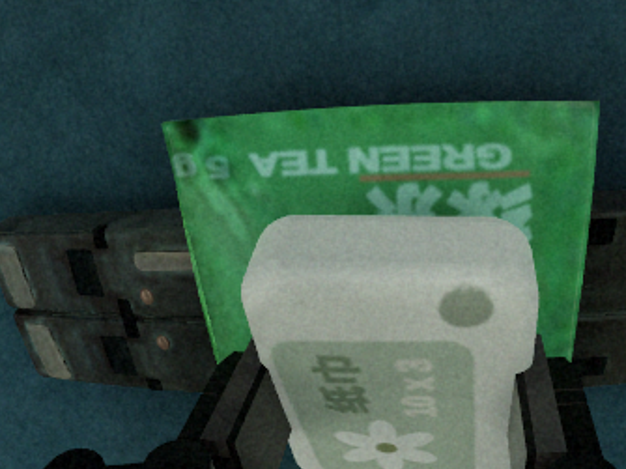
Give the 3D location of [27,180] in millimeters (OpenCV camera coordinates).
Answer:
(-97, -16, 175)

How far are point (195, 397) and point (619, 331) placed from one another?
0.145m

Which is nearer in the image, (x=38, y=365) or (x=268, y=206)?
(x=268, y=206)

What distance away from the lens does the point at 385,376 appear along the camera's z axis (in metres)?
0.105

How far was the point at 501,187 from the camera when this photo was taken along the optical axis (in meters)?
0.116

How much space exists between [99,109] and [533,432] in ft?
0.461

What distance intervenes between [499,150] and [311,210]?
0.044 m

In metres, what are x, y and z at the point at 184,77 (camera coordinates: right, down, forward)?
(-0.036, -0.041, 0.147)

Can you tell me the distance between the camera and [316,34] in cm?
13.5

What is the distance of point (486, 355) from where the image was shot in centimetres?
9.6

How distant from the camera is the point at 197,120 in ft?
0.413

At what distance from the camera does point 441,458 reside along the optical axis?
12.3 cm

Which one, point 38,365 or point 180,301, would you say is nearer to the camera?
point 180,301

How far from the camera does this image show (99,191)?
169 millimetres

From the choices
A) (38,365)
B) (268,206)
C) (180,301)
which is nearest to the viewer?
(268,206)

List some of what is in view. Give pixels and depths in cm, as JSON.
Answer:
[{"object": "small tissue pack", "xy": [333, 301], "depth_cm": 9.4}]

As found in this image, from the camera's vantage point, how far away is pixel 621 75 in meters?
0.121
